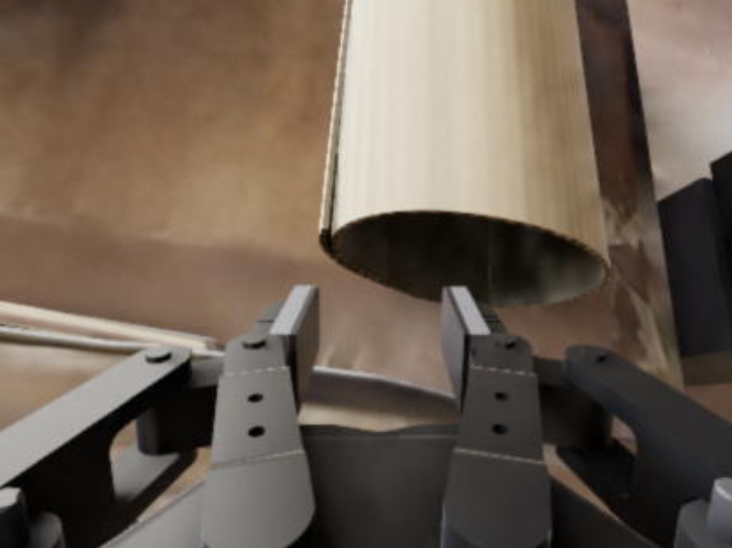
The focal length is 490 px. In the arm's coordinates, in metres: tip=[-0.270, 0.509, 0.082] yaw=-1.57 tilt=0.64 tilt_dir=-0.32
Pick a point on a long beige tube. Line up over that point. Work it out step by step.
Long beige tube: pixel (475, 150)
Spot straight below the gripper: (325, 365)
Error right in the image ≈ 0.034 m
Error up in the image ≈ 0.064 m
Image right, in the arm's axes = (cos(yaw), sin(yaw)) = (cos(-1.57), sin(-1.57)) = (0.001, -1.000)
Image up, in the arm's axes = (-sin(yaw), cos(yaw)) = (1.000, 0.001)
Move = error right × image right + error up × image up = 0.034 × (0.001, -1.000) + 0.064 × (1.000, 0.001) = (0.064, -0.034) m
Goal = tip + move = (-0.270, 0.509) + (0.064, -0.034) = (-0.206, 0.475) m
Length of the move = √(0.064² + (-0.034)²) = 0.072 m
Already lined up (within 0.02 m)? 0.072 ≥ 0.02, so no
